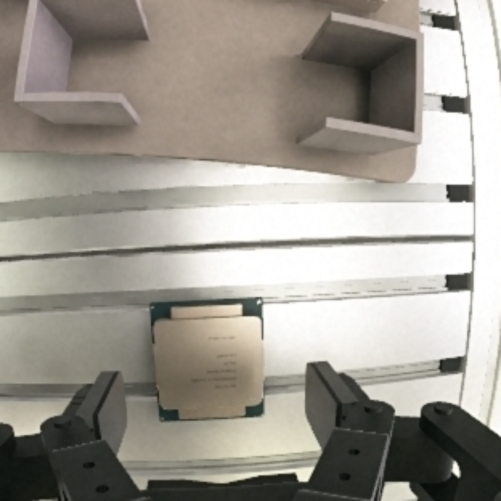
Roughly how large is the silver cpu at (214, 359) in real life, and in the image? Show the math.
Real span: about 4.4 cm
Edges: (154, 362), (263, 357)
Span in pixels = sqrt((263 - 154)^2 + (362 - 357)^2) = 109 px
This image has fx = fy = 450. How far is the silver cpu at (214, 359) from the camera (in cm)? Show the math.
Depth = focal length * real span / span in pixels = 450 * 4.4 / 109 = 18.2 cm
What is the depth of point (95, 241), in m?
0.174
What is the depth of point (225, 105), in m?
0.160
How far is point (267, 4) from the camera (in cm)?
15.3
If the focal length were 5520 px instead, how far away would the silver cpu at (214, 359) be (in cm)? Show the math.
Depth = focal length * real span / span in pixels = 5520 * 4.4 / 109 = 222.8 cm
